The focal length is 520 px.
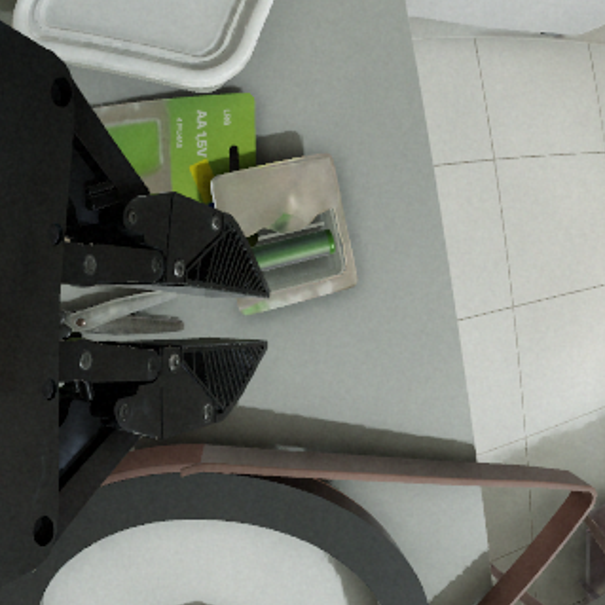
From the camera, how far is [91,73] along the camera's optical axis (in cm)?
26.1

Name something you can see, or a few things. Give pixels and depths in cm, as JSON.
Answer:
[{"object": "green battery", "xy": [293, 253], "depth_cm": 27.5}, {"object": "black handled scissors", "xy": [116, 310], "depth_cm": 27.5}]

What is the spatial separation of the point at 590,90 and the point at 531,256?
24.15 inches

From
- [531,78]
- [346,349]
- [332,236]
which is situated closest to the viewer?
[332,236]

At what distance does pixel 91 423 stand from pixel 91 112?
0.071 metres

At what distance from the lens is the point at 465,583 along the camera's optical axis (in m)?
0.339

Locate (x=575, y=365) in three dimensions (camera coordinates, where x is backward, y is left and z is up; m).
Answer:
(-1.510, -0.886, -0.199)

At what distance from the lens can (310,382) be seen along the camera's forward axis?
0.301 metres

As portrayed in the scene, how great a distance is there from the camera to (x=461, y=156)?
4.482ft

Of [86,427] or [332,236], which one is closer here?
[86,427]

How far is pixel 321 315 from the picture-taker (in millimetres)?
298

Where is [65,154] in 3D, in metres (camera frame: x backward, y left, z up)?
(-0.077, 0.040, 0.024)

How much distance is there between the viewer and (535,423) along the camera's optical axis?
1.513 metres

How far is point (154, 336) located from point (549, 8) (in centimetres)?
136.1

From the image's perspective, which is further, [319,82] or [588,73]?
[588,73]

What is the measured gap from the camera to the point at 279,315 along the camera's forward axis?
0.294 metres

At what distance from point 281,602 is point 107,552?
4.61 inches

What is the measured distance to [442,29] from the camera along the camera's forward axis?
130.1 cm
